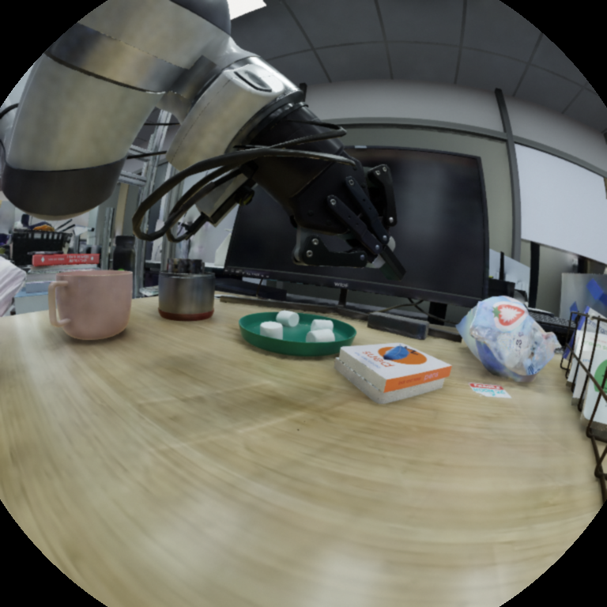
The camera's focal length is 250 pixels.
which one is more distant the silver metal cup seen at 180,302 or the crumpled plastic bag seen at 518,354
The silver metal cup.
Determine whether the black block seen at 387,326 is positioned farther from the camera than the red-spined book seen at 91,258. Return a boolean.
False
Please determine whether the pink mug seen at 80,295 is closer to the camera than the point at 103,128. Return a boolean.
False
